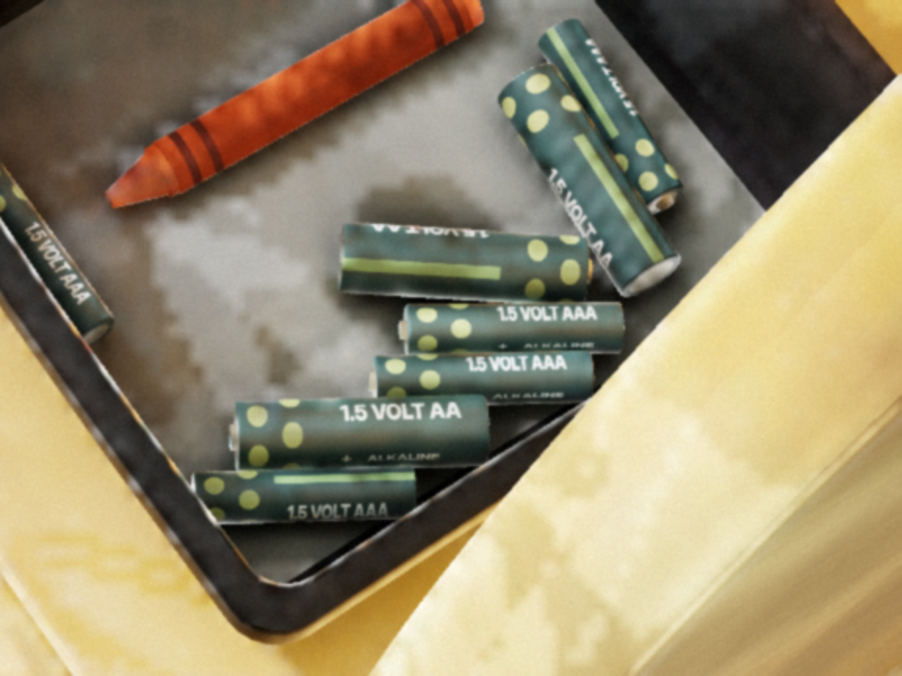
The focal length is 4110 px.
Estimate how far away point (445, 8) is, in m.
0.85
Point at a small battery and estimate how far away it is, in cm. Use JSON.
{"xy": [357, 498], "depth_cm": 80.0}
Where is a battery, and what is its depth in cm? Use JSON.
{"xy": [389, 431], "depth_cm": 80.2}
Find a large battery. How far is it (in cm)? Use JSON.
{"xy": [584, 191], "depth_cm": 82.7}
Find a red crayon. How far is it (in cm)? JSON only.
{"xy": [359, 49], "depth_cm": 84.1}
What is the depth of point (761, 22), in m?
0.82
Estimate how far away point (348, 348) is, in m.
0.82
